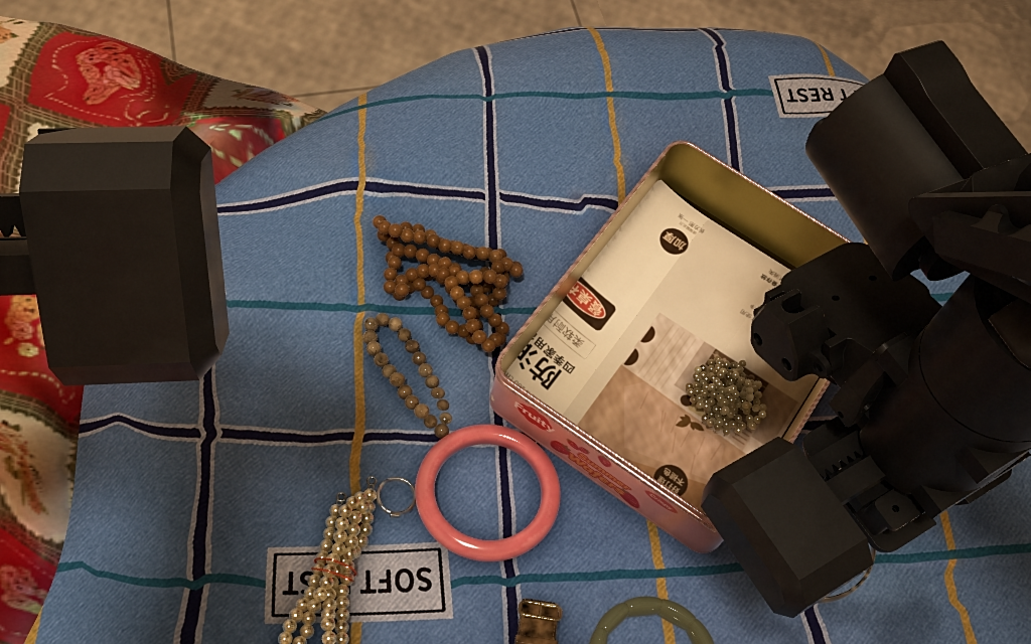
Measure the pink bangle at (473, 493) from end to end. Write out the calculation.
Physical size ~ 7.9 cm
Edges: (414, 493), (560, 493)
Size in the image = 560 - 414 = 146 px
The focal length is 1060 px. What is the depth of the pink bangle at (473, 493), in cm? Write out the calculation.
Depth = focal length * physical size / size in the image = 1060 * 7.9 / 146 = 57.4 cm
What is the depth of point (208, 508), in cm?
55.4
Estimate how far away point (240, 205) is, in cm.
67.1
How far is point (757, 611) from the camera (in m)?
0.568
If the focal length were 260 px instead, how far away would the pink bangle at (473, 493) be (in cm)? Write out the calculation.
Depth = focal length * physical size / size in the image = 260 * 7.9 / 146 = 14.1 cm
